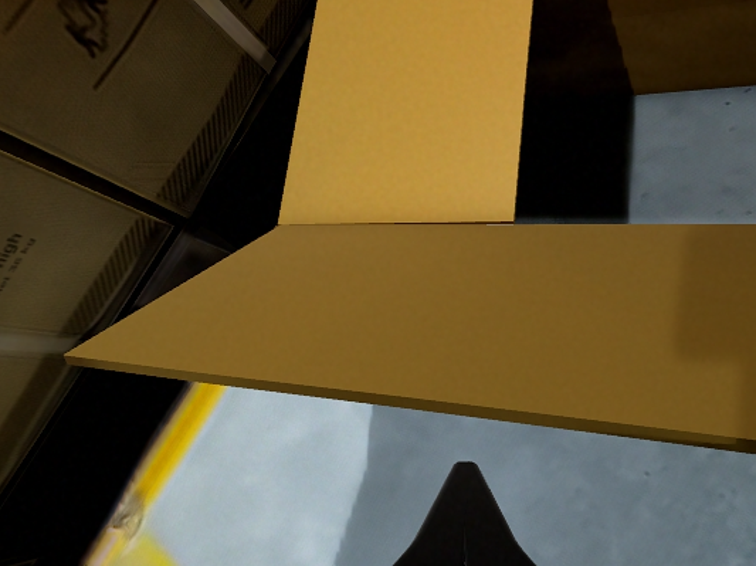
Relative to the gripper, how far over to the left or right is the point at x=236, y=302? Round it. left: 0.09 m
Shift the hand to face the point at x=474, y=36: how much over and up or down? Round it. right: 0.00 m and up: 0.10 m
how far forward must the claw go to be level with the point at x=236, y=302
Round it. 0.10 m
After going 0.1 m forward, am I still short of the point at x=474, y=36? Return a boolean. true
